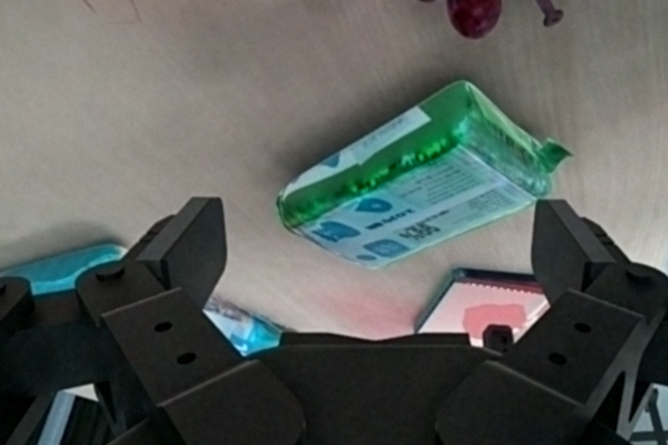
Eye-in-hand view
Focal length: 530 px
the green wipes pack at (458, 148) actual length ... 11.8 cm.
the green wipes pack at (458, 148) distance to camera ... 21.1 cm.
